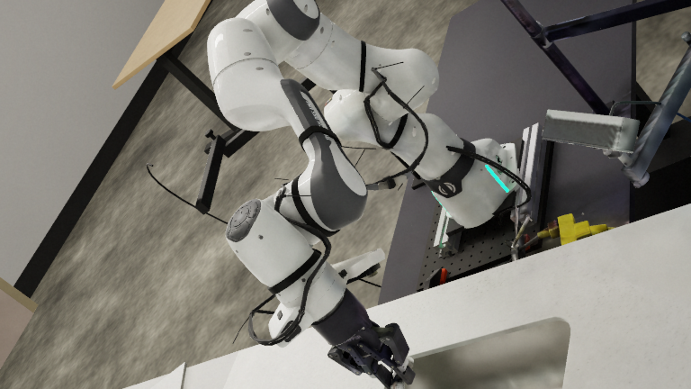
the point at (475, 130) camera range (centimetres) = 237
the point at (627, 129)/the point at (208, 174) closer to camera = point at (627, 129)
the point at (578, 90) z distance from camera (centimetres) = 198
